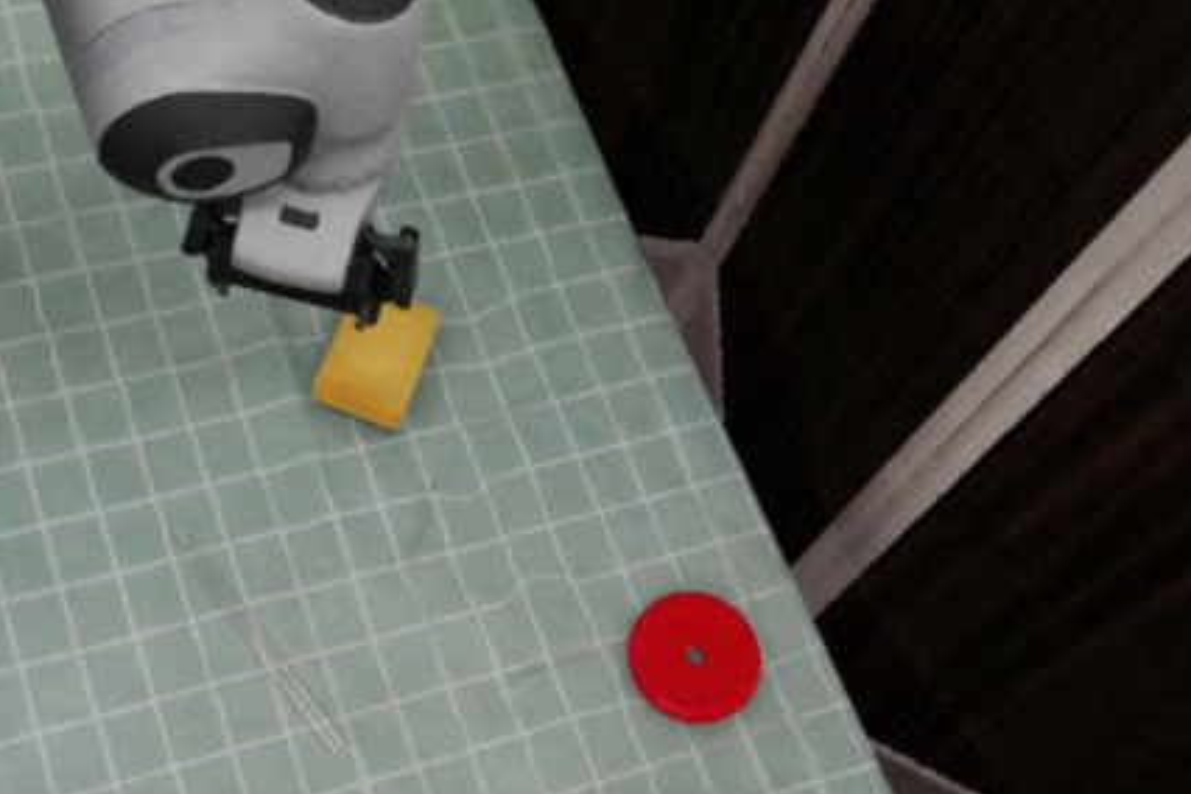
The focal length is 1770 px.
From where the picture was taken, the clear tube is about 1.2 meters away.
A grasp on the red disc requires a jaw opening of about 0.1 meters.
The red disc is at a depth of 1.3 meters.
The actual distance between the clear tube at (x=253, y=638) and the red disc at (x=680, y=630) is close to 0.3 meters.
